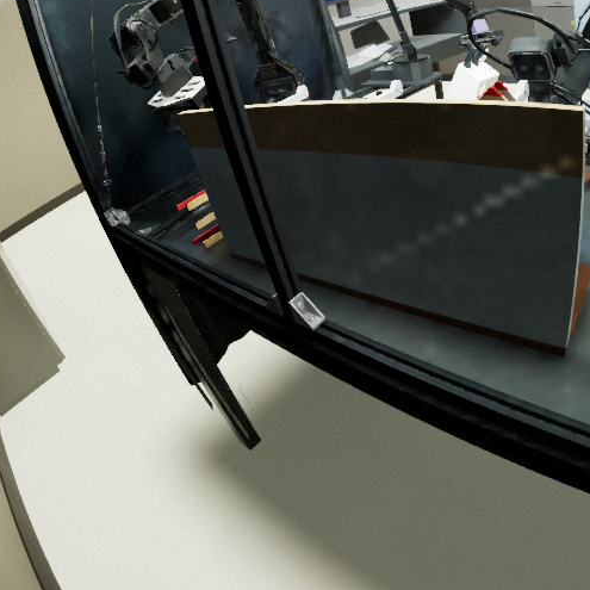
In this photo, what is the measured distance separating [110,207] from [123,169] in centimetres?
9.0

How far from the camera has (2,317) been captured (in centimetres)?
162.8

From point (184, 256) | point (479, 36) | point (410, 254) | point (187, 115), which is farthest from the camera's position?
point (479, 36)

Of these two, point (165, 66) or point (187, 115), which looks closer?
point (187, 115)

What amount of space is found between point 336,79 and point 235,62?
0.316 metres

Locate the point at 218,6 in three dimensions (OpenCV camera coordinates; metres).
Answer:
(-0.215, -0.719, 0.965)

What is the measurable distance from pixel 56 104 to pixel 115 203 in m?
0.248

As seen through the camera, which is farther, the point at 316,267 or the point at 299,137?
the point at 316,267

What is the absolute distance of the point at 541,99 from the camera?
15.96 inches

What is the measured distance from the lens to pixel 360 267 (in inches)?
18.51

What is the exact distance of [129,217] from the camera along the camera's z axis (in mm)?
920

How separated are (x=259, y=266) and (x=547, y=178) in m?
0.418

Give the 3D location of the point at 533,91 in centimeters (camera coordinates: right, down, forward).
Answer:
(26.0, -22.2, 40.8)

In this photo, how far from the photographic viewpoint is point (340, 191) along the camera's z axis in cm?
42.0

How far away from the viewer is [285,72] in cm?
86.8

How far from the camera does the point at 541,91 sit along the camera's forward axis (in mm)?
401

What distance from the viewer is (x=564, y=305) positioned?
1.050 ft
